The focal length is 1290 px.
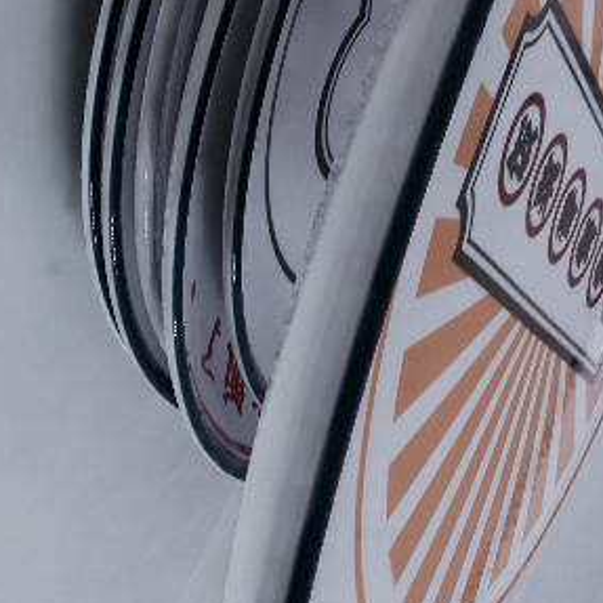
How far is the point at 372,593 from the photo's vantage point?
13.0cm

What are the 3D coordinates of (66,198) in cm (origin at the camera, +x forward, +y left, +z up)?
(25.3, 4.7, 2.0)

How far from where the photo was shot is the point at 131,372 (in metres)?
0.30

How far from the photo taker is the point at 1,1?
0.21 meters

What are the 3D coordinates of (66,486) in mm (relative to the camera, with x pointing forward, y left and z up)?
(297, 54, -42)

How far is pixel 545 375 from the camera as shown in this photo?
0.17 meters

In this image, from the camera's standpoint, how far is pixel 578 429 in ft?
0.64

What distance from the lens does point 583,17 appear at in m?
0.13

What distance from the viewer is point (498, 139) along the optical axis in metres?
0.12

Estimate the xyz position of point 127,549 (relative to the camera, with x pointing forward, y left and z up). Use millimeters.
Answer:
(335, 45, -64)

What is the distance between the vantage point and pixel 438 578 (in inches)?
5.87

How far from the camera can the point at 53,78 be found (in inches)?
9.24

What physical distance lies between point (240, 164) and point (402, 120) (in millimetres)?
142
